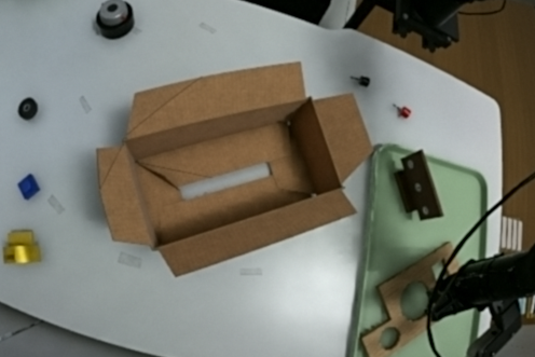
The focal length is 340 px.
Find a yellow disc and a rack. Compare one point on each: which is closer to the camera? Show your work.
Yellow disc: at (22, 243), depth ≈ 31.1 cm
Rack: at (417, 193), depth ≈ 51.0 cm
Comparison: 31.1 < 51.0
Answer: yellow disc
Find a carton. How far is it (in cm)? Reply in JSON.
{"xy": [321, 145], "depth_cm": 42.4}
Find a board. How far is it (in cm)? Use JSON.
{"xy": [389, 289], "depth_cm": 48.2}
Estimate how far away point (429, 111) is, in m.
0.603
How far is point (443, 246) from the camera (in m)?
0.534
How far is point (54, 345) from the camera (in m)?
0.292
